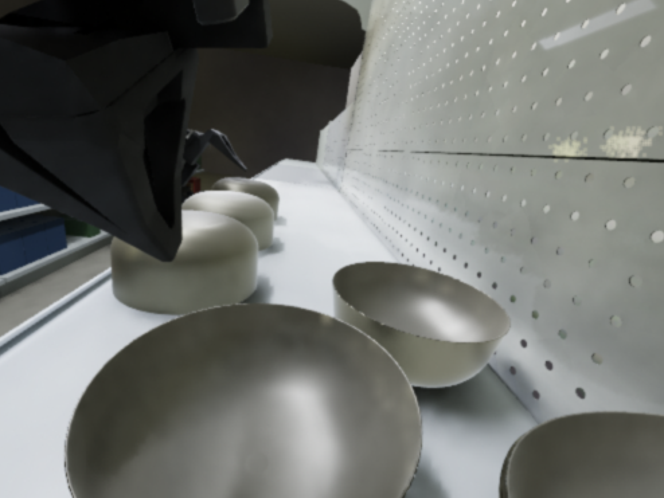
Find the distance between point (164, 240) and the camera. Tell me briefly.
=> Approximately 117 mm.
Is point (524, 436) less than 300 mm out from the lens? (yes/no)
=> yes
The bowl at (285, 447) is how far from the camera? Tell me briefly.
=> 146 mm or so.
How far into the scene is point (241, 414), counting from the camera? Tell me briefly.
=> 158 mm or so.
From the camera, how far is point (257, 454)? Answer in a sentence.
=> The depth is 142 mm.
